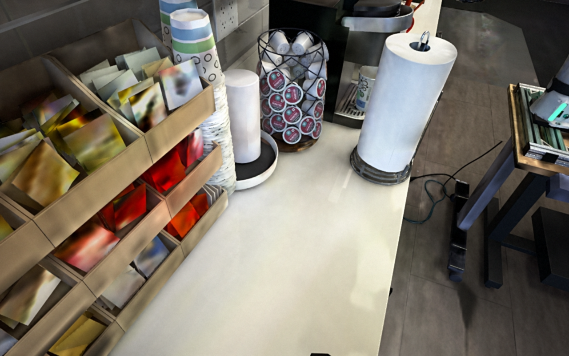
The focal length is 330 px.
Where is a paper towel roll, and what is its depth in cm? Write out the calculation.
Pixel: (399, 99)
Edge pixels: (373, 88), (431, 113)
Size in pixels = sqrt((431 - 373)**2 + (113 - 88)**2) = 63 px
Real size ~ 13.8 cm
Depth = focal length * real size / size in pixels = 330 * 13.8 / 63 = 72.3 cm
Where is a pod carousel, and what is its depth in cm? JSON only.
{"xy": [286, 94], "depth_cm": 79.5}
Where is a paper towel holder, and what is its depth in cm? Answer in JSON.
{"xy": [364, 166], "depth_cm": 84.2}
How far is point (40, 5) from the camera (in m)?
0.467
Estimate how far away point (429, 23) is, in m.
1.681
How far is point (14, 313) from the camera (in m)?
0.383
